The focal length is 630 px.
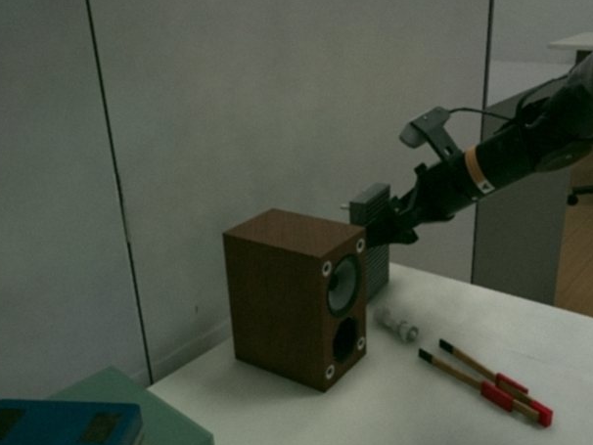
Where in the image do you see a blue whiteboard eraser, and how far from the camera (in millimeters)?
(69, 439), 409 millimeters

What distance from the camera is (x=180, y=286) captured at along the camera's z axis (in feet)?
2.298

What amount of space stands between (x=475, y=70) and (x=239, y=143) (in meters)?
0.632

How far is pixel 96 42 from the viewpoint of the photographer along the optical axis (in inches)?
22.24

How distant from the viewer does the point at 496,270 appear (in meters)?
1.680

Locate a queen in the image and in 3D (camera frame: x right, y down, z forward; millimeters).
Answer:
(407,332), at (125, 123, 701)

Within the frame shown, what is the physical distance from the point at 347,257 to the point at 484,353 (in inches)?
7.95

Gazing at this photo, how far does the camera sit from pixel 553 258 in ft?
6.863

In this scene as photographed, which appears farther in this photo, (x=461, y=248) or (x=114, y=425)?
(x=461, y=248)

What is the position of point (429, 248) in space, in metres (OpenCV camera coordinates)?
(0.251, 0.050, 1.179)

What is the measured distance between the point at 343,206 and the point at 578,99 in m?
0.292

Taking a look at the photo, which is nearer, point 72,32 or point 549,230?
point 72,32

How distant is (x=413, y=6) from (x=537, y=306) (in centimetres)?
49.0

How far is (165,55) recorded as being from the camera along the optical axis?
0.625 m

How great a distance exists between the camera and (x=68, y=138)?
0.561 meters

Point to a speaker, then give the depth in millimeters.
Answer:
[287,261], 600 millimeters

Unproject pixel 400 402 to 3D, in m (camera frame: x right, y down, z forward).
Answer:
(0.103, 0.178, 0.611)

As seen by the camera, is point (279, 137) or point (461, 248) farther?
point (461, 248)

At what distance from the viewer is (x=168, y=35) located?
62.4 centimetres

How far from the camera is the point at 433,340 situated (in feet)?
2.332
